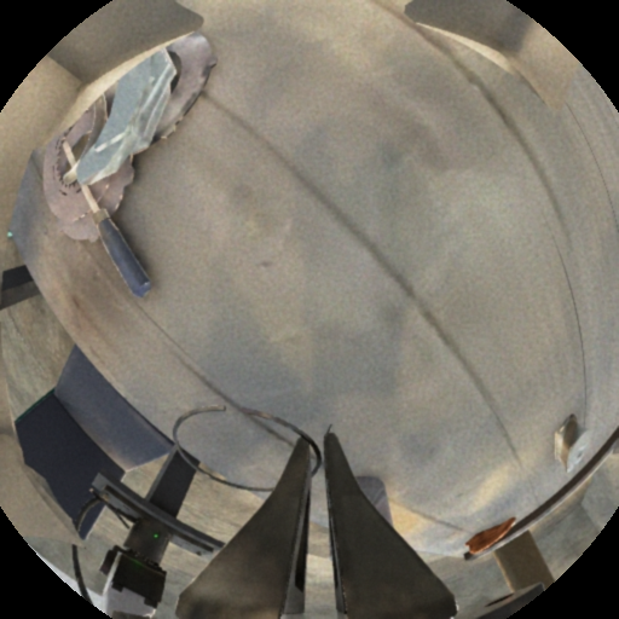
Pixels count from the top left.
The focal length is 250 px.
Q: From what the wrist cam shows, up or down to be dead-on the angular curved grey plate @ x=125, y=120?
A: Up
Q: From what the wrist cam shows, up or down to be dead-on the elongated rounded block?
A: Down
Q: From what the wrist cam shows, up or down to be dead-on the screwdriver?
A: Up
